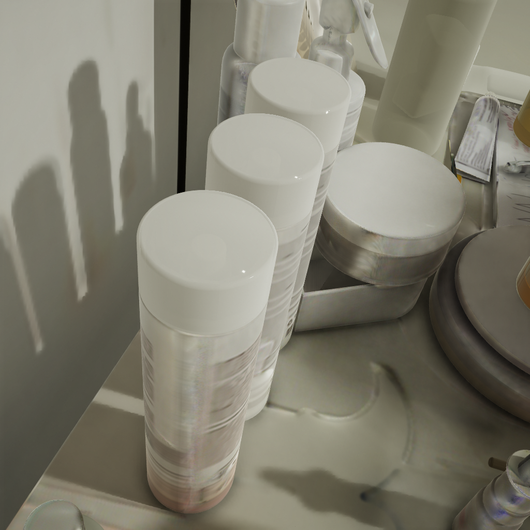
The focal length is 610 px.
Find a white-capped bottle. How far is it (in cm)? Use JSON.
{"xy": [202, 447], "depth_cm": 26.6}
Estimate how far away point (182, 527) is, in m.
0.316
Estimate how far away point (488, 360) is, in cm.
38.0
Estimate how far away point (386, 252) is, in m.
0.371
